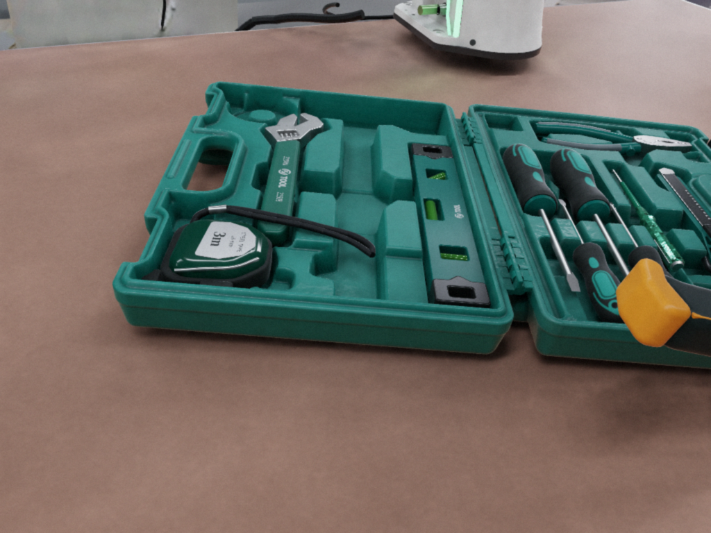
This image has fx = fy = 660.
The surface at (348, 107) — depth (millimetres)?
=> Around 665 mm
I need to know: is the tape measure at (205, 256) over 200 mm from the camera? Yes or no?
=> Yes
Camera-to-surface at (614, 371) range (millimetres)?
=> Around 433 mm
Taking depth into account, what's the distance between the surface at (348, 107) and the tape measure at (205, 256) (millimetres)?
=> Around 302 mm
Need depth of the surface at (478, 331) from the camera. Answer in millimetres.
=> Around 403 mm
